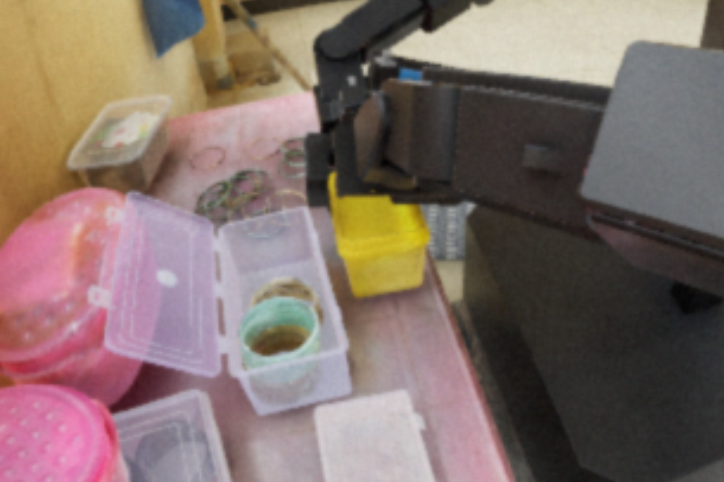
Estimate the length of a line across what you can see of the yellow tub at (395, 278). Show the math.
Actual span ≈ 7.5 cm
Edges: (349, 279), (424, 267)
Span in the image = √((424 - 349)² + (279 - 267)²) = 76 px
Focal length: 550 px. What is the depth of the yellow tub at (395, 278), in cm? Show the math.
Depth = focal length × actual span / span in the image = 550 × 7.5 / 76 = 54.3 cm
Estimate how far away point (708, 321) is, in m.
0.730
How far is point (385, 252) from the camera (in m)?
0.514
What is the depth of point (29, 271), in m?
0.452
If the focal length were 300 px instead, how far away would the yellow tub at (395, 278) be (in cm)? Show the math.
Depth = focal length × actual span / span in the image = 300 × 7.5 / 76 = 29.6 cm
